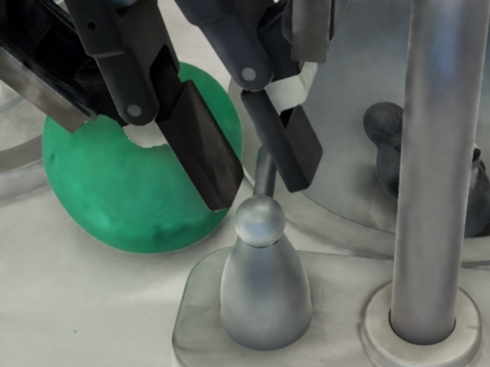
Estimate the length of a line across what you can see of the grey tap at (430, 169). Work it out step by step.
Real size ~ 1.9 cm
Edges: (400, 166), (470, 174)
Apparent size = sqrt((470 - 400)**2 + (174 - 166)**2) = 70 px
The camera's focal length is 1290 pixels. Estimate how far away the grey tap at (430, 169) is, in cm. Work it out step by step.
Depth = focal length * real size / apparent size = 1290 * 1.9 / 70 = 35.0 cm
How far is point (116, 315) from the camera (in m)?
0.436
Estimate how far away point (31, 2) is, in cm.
39.3
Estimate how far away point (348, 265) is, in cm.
42.8
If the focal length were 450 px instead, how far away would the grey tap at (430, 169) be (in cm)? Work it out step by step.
Depth = focal length * real size / apparent size = 450 * 1.9 / 70 = 12.2 cm
